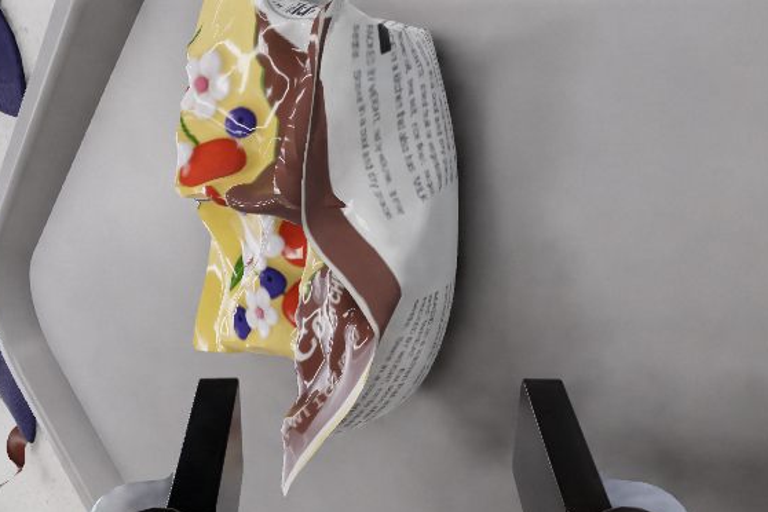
> How far across, left or right, is the spot at (761, 321) from the jaws?
7.4 centimeters to the right to line up with the spot at (761, 321).
> left or right to line up w/ the spot at (453, 180)?
My answer: right.
> Tell me whether the hand should shift up or down, as the wrist camera sees it, to point at the spot at (761, 321).
Up in the wrist-cam view.
